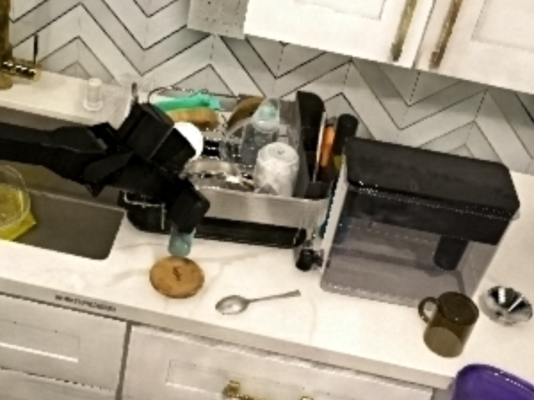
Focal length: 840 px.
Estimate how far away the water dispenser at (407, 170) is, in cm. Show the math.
True size ≈ 28.8 cm
Edge pixels: (345, 160), (516, 189)
Apparent size = √((516 − 345)² + (189 − 160)²) = 173 px
Distance from the camera = focal length × true size / apparent size = 840 × 28.8 / 173 = 139.8 cm
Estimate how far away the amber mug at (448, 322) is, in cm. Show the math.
True size ≈ 10.7 cm
Edge pixels: (448, 292), (448, 356)
Apparent size = 356 − 292 = 64 px
Distance from the camera = focal length × true size / apparent size = 840 × 10.7 / 64 = 140.4 cm
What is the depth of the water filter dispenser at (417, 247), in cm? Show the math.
True size ≈ 27.8 cm
Edge pixels: (329, 218), (486, 271)
Apparent size = √((486 − 329)² + (271 − 218)²) = 166 px
Distance from the camera = focal length × true size / apparent size = 840 × 27.8 / 166 = 140.7 cm
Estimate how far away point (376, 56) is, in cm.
142.3
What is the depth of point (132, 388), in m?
1.497
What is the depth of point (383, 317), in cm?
144.8
